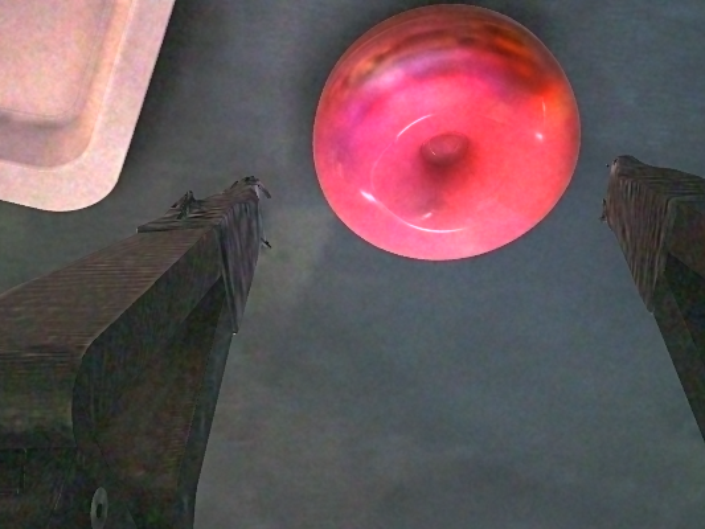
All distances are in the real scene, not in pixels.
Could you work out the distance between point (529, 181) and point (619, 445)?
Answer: 15.1 centimetres
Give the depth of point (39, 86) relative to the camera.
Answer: 17.1 centimetres
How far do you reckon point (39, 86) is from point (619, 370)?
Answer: 19.0 centimetres
